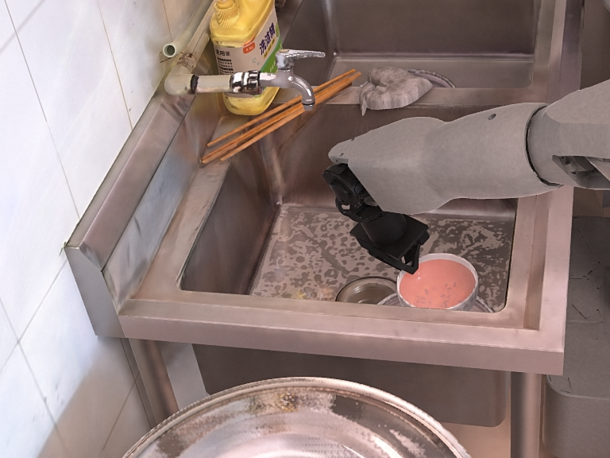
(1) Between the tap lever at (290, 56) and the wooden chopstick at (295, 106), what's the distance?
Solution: 0.24 m
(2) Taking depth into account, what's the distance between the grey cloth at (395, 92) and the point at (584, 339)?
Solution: 0.64 m
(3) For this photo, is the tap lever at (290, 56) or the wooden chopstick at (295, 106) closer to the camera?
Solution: The tap lever
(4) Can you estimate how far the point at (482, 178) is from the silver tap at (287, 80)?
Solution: 0.42 m
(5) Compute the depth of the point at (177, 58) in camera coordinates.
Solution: 1.64 m
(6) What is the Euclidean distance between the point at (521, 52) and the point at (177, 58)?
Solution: 0.83 m
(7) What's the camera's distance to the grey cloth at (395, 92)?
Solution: 1.67 m
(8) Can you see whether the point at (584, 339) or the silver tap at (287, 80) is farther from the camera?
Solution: The point at (584, 339)
